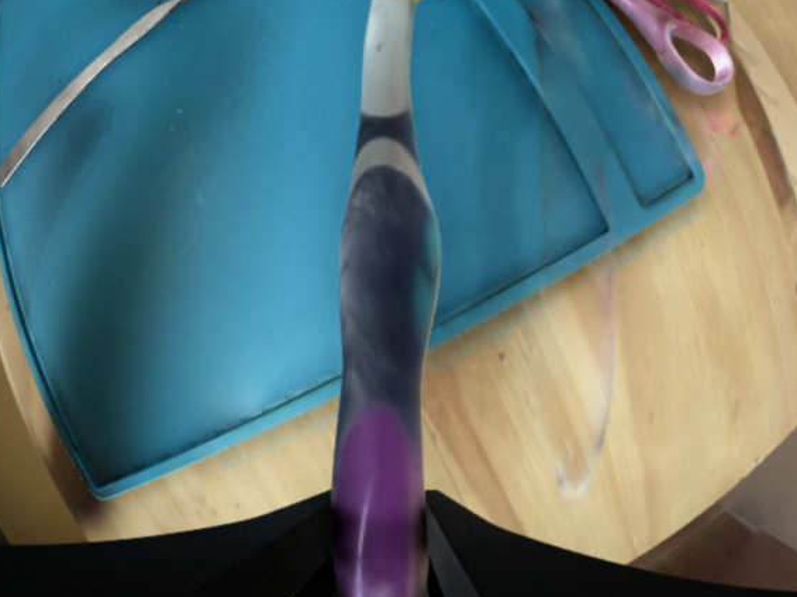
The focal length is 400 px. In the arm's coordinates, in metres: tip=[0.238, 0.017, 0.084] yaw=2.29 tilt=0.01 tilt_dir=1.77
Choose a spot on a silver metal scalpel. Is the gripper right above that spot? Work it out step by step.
Silver metal scalpel: at (73, 90)
Where the gripper would land: (390, 451)
Offset right in the picture ≈ -0.119 m
Offset up in the picture ≈ 0.121 m
Picture right, in the arm's axes = (cos(yaw), sin(yaw)) = (cos(2.29), sin(2.29)) = (-0.659, 0.752)
Picture up, in the arm's axes = (-sin(yaw), cos(yaw)) = (-0.752, -0.659)
Move = offset right × picture right + offset up × picture up = -0.119 × (-0.659, 0.752) + 0.121 × (-0.752, -0.659) = (-0.013, -0.169) m
Target = tip + move = (0.238, 0.017) + (-0.013, -0.169) = (0.225, -0.152) m
Length of the move = √((-0.013)² + (-0.169)²) = 0.169 m
Lined up (within 0.02 m)? 0.169 ≥ 0.02, so no
